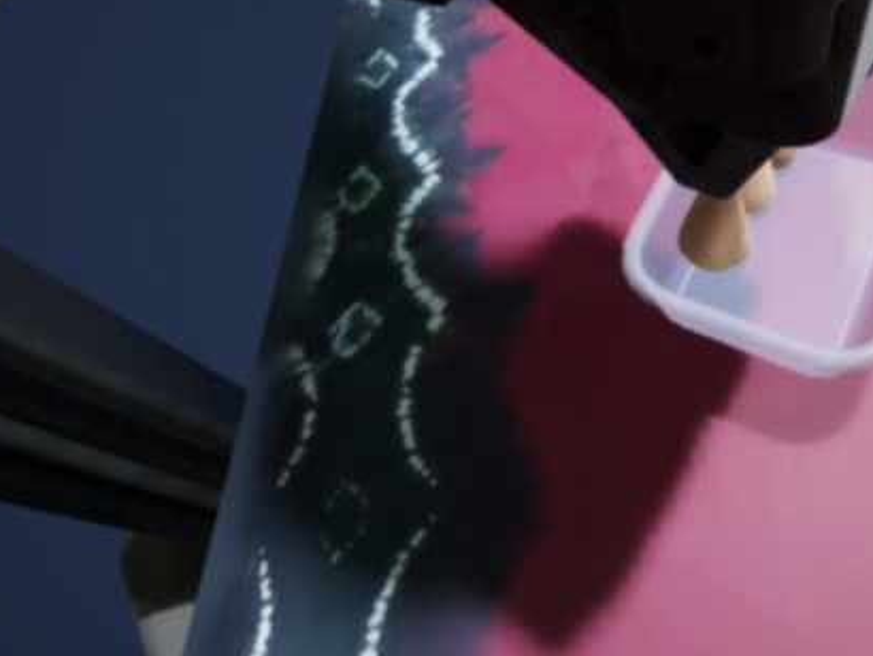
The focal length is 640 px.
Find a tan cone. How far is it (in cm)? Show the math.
Pixel: (716, 248)
Opposite edges: (679, 233), (742, 230)
Apparent size = √((742 − 679)² + (233 − 230)²) = 63 px
Actual size ≈ 1.7 cm
Depth = focal length × actual size ÷ apparent size = 640 × 1.7 ÷ 63 = 17.3 cm
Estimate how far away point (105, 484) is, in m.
0.465
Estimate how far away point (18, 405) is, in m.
0.384
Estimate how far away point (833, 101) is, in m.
0.069
